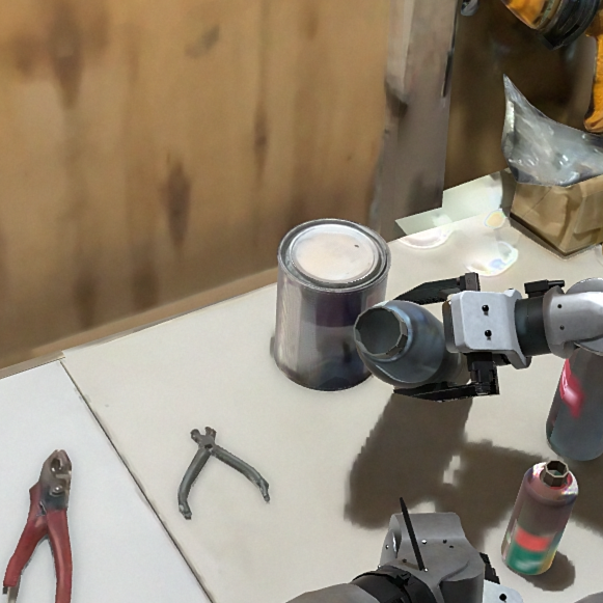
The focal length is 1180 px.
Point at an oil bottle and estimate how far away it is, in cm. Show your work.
Location: (555, 492)
Endpoints: (513, 507), (566, 525)
Size in the image = √((566 − 513)² + (525 − 507)²) = 56 px
Real size ≈ 4.6 cm
Depth = focal length × real size / size in the image = 1180 × 4.6 / 56 = 96.9 cm
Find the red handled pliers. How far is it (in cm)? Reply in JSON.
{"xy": [52, 482], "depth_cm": 107.5}
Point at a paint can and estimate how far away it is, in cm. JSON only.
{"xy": [320, 352], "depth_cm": 114.6}
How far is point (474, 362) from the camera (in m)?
0.927
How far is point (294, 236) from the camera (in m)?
1.138
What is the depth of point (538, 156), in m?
1.310
